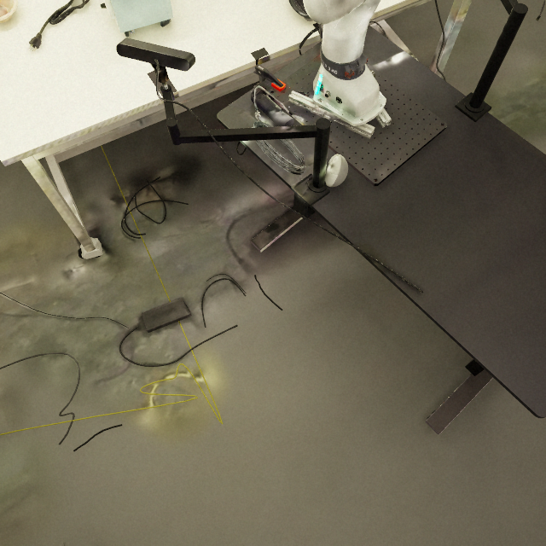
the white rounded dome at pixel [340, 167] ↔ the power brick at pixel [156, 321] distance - 1.09 m.
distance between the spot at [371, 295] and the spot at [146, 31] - 1.30 m.
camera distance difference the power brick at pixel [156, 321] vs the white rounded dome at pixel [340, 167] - 0.73 m.
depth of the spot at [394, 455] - 1.96 m.
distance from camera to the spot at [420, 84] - 1.62 m.
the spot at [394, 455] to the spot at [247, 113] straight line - 1.32 m.
